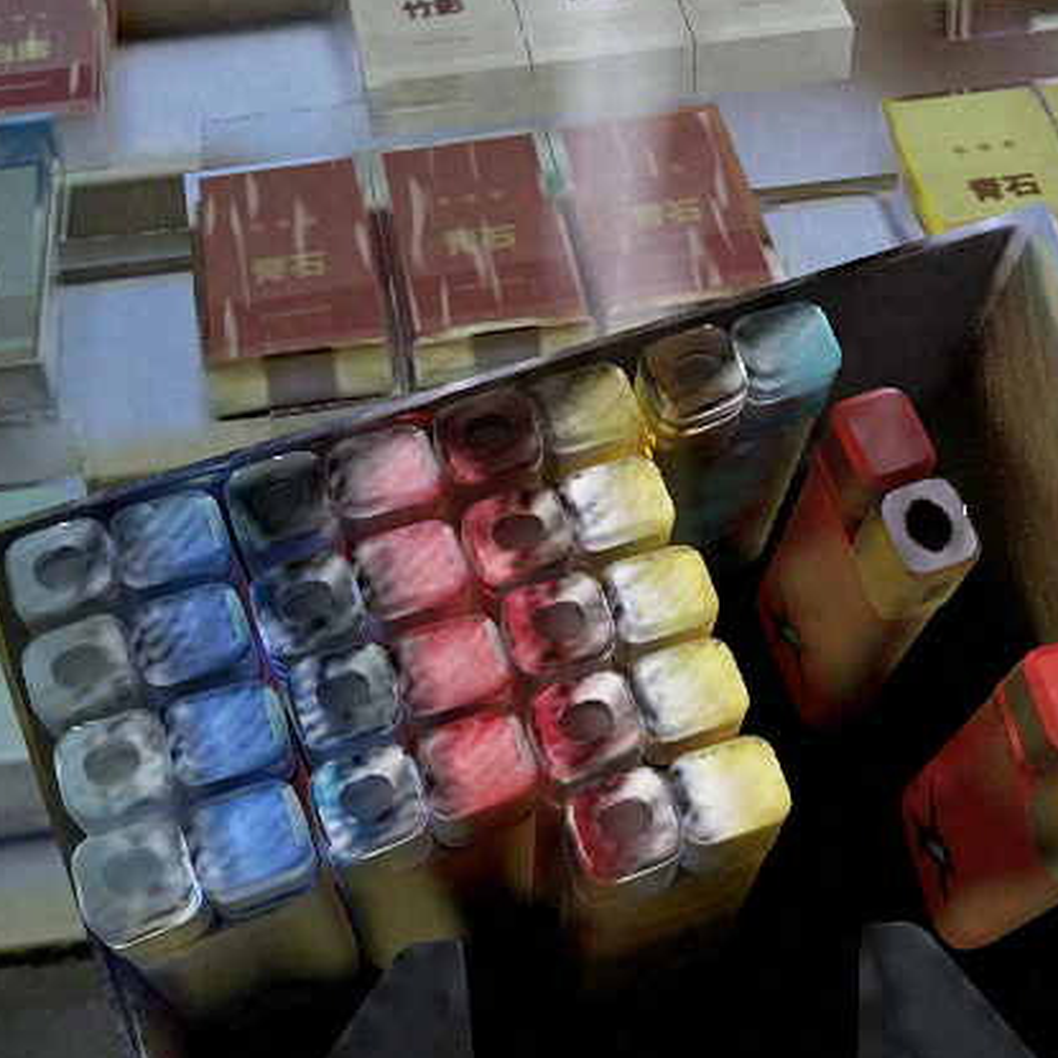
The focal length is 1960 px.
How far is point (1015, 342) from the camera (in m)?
0.252
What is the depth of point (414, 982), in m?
0.096
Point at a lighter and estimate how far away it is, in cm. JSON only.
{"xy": [646, 870], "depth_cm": 19.8}
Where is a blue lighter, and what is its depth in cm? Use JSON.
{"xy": [238, 885], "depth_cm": 19.5}
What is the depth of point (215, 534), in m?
0.211
